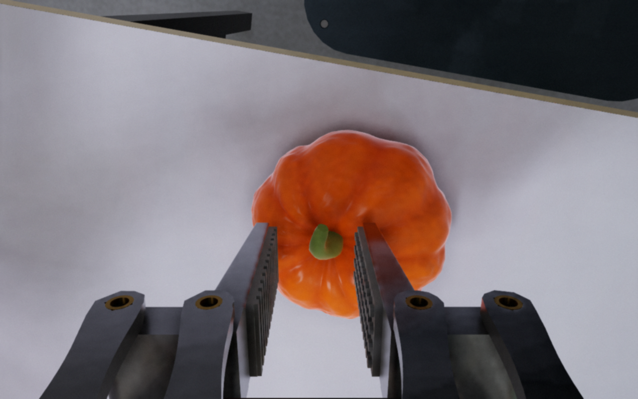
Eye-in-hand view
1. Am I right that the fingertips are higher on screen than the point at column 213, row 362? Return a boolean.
True
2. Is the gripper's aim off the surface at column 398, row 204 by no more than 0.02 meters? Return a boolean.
False
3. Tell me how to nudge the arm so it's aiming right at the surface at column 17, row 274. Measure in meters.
left: 0.179, then down: 0.055
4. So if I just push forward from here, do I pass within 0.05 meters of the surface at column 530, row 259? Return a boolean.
False
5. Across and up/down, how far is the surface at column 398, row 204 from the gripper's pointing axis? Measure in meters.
right: 0.031, then up: 0.017
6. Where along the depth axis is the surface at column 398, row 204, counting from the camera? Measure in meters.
0.164
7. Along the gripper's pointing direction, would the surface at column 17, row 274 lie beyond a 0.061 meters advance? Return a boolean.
True
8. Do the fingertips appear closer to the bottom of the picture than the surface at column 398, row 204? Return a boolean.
True
